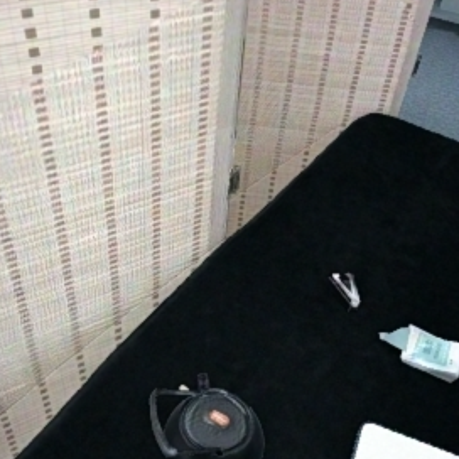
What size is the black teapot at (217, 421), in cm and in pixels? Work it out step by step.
True size ≈ 6.7 cm
Opposite edges: (183, 418), (247, 424)
Apparent size = sqrt((247 - 183)^2 + (424 - 418)^2) = 64 px
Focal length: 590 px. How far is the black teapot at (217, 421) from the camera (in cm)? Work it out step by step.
Depth = focal length * true size / apparent size = 590 * 6.7 / 64 = 61.8 cm
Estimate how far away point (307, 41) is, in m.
1.14
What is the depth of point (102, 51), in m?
0.60
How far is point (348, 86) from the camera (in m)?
1.20
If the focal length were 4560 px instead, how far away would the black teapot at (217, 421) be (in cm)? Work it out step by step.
Depth = focal length * true size / apparent size = 4560 * 6.7 / 64 = 477.4 cm
